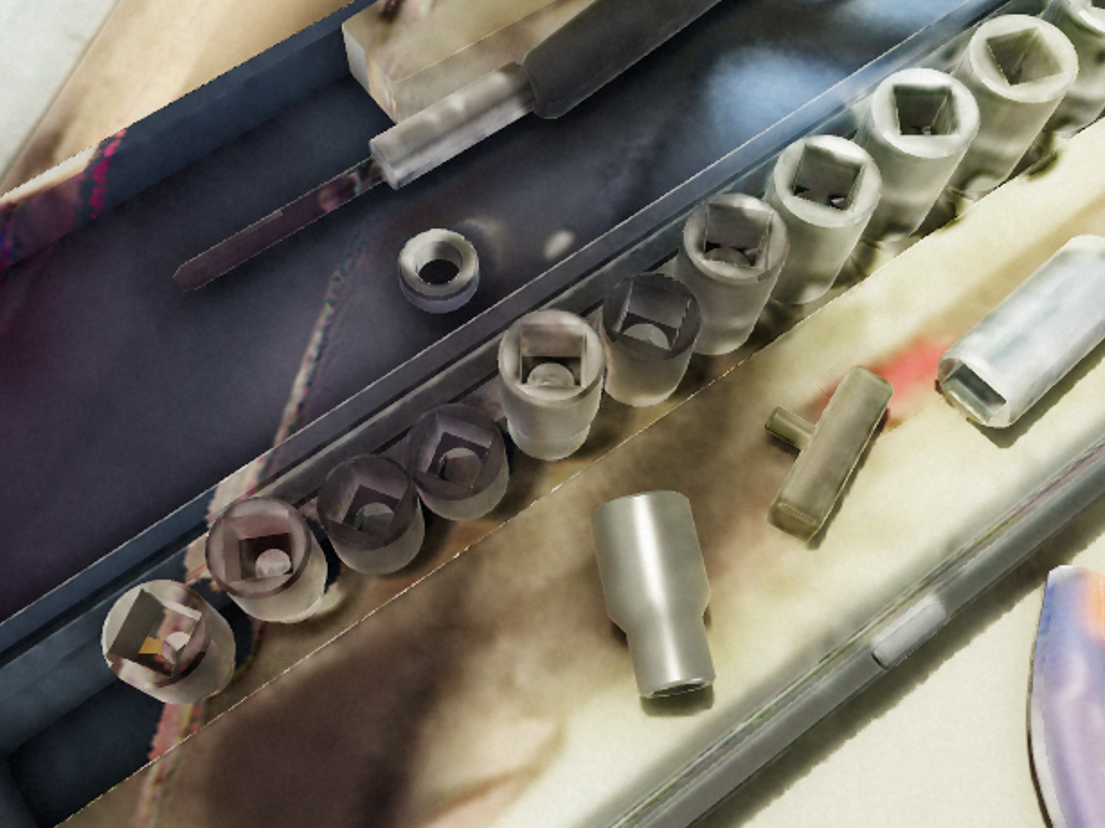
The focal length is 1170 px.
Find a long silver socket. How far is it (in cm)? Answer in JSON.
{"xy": [1005, 353], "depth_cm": 24.5}
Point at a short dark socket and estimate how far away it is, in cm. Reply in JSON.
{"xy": [344, 506], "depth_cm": 24.8}
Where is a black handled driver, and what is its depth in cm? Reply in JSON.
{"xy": [492, 99], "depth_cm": 28.7}
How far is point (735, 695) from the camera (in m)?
0.240
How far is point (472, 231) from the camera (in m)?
0.293
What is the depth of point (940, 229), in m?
0.280
